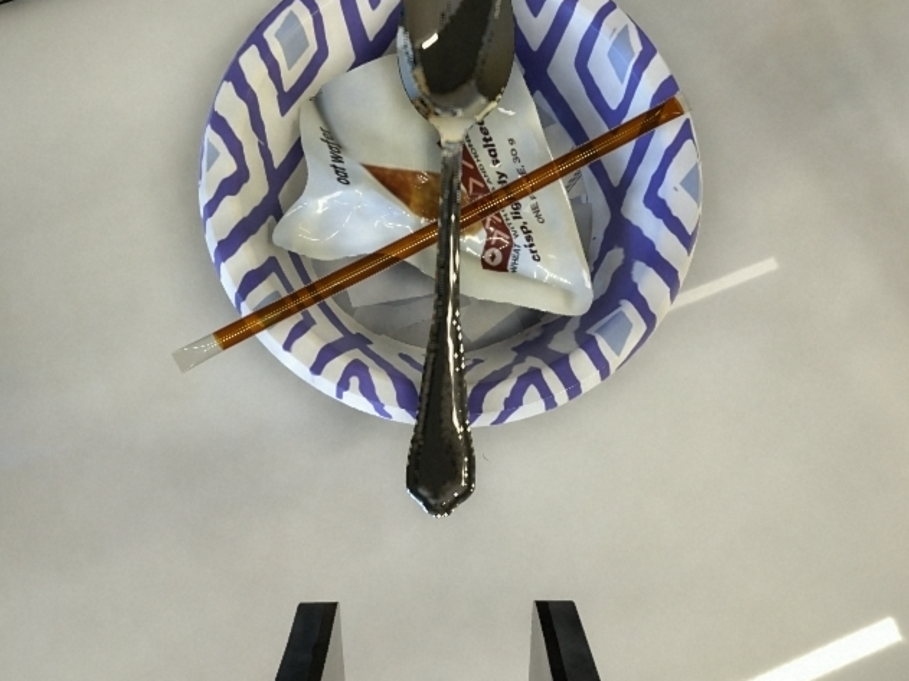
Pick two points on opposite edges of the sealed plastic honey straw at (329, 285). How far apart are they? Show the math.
True span ≈ 8.2 cm
Endpoints: (175, 363), (437, 232)
Span in pixels = √((437 − 175)² + (363 − 232)²) = 293 px
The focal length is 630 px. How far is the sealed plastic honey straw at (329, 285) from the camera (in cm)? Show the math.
Distance from the camera = focal length × true span ÷ span in pixels = 630 × 8.2 ÷ 293 = 17.6 cm
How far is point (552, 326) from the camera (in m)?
0.208
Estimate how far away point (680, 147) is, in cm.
19.0
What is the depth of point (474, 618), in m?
0.210
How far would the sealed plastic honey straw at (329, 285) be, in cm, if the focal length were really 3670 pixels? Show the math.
Distance from the camera = focal length × true span ÷ span in pixels = 3670 × 8.2 ÷ 293 = 102.7 cm
